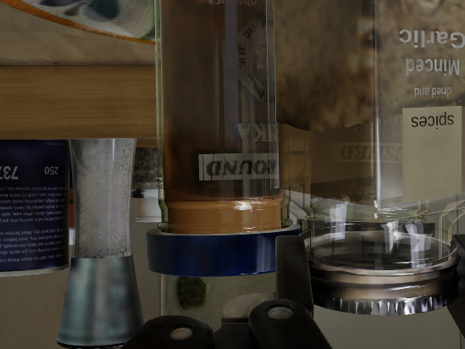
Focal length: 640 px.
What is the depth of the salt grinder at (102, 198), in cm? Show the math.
Real size ≈ 4.3 cm
Edges: (73, 198), (132, 198)
Apparent size = 132 - 73 = 59 px
Distance = focal length * real size / apparent size = 640 * 4.3 / 59 = 46.6 cm
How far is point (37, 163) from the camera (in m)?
0.466
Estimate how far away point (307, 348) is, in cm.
10.8
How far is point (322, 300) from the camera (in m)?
0.152
